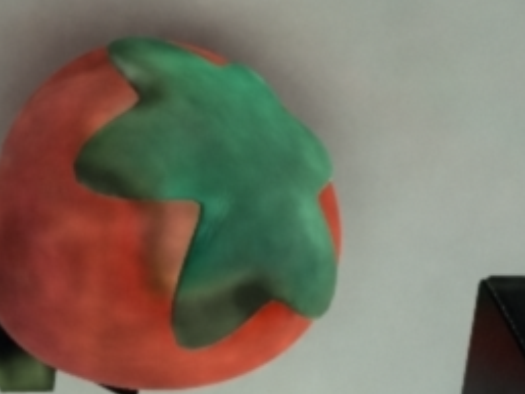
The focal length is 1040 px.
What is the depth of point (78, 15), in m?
0.160
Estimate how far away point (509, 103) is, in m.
0.170
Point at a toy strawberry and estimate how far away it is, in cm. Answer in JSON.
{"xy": [160, 176], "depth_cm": 12.2}
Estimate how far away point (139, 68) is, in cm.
13.1
